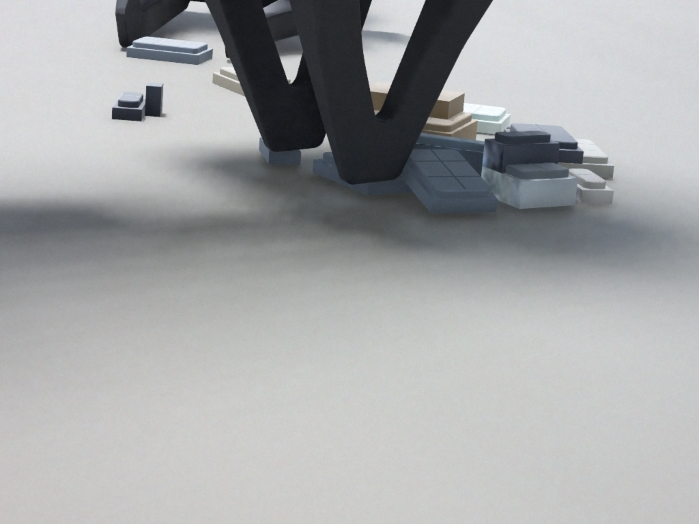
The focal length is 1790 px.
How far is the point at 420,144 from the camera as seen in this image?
417 mm

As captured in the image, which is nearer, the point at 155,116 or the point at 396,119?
the point at 396,119

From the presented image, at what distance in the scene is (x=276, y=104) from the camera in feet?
1.375

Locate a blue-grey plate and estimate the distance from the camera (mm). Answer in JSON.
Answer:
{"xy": [190, 52], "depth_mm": 564}

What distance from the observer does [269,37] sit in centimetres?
41.4

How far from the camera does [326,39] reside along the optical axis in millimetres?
373

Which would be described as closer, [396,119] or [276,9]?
[396,119]

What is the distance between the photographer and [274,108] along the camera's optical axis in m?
0.419

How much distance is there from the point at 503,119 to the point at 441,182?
0.101 m

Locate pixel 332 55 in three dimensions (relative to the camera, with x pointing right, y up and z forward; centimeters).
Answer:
(-0.4, 4.3, 37.7)

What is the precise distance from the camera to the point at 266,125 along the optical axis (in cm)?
41.9

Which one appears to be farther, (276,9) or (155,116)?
(276,9)

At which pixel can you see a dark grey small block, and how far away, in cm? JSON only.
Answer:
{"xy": [122, 109], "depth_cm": 46.7}

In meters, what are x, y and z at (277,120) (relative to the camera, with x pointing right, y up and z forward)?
(-0.017, 0.033, 0.420)

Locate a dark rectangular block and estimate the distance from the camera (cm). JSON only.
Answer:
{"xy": [517, 142], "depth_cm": 40.7}

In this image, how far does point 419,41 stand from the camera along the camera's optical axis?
393 mm

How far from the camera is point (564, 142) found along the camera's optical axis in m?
0.439

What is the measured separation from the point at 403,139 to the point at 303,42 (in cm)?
3.4
